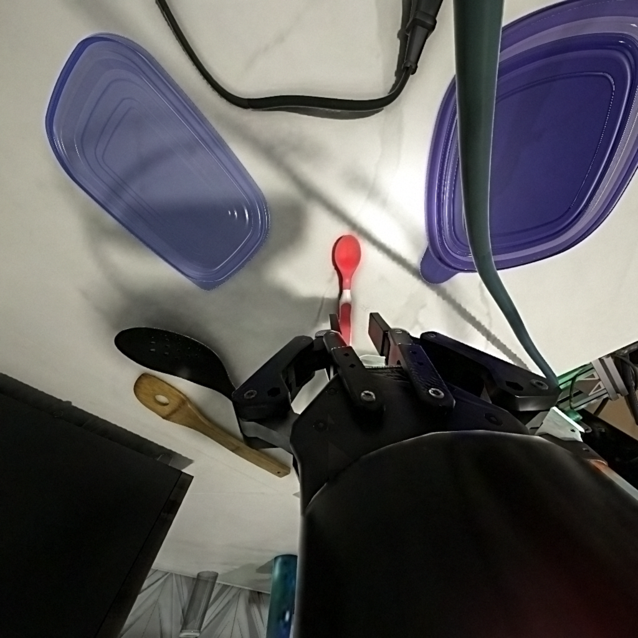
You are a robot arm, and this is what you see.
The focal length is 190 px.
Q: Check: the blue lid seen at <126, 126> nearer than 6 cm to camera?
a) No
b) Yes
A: a
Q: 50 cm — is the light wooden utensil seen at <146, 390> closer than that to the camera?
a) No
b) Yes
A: b
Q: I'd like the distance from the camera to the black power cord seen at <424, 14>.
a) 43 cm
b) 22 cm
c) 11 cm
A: c
